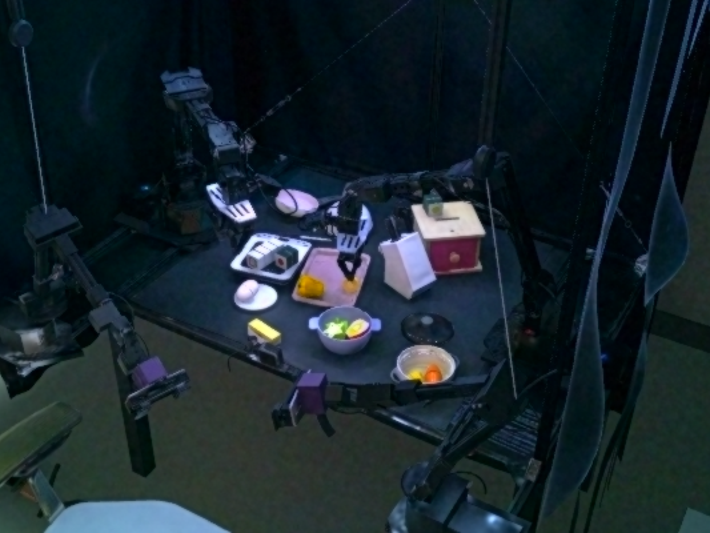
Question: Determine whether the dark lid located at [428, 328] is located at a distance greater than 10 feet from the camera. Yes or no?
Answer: no

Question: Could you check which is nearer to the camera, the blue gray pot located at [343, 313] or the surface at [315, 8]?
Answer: the blue gray pot located at [343, 313]

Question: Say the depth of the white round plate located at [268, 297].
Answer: approximately 7.2 feet

